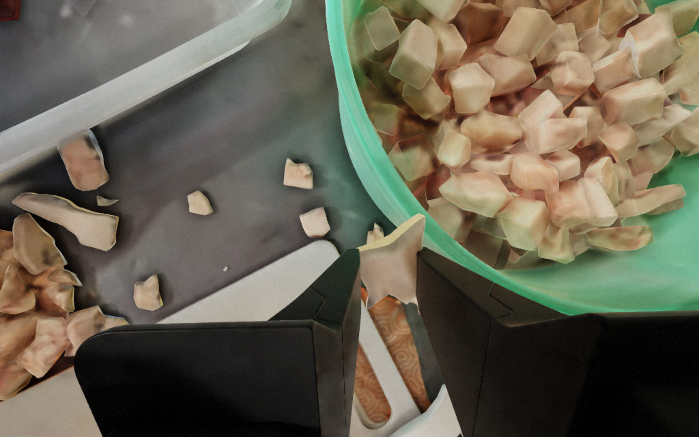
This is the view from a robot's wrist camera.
Depth reading at the beige pointed fragment at pixel column 394, row 264? I need it in millimeters. Digits only. -> 103
what is distance between the spot at column 107, row 284 and the long pale meat scrap at pixel column 95, row 233
I need it in millimeters. Digits only. -> 42
What is the distance between the camera and the long pale meat scrap at pixel column 95, row 233? I need it in millimeters. Digits only. -> 246
